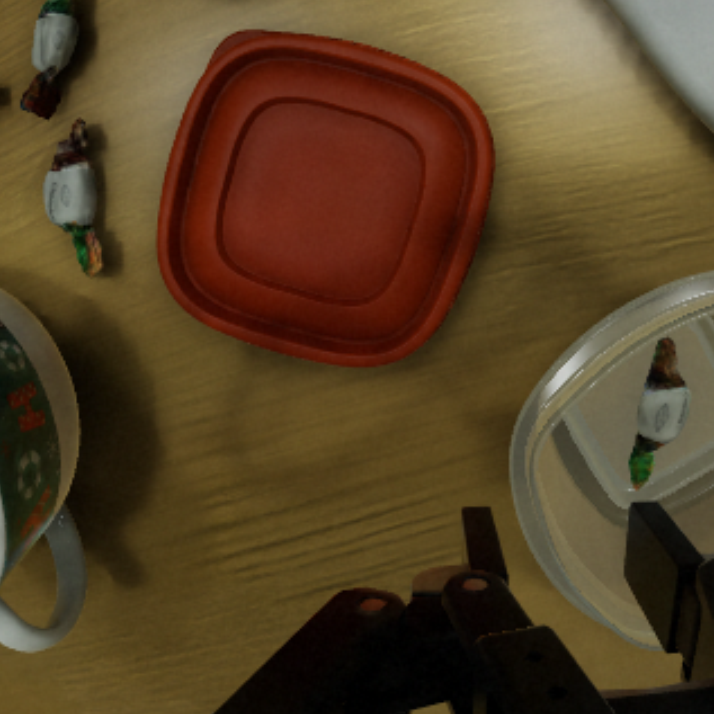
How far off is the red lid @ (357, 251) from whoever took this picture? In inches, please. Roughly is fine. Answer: Around 10in.
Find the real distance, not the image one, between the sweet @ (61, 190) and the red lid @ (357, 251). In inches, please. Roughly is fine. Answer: My estimate is 4in.
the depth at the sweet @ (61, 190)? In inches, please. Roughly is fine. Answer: Close to 9in.
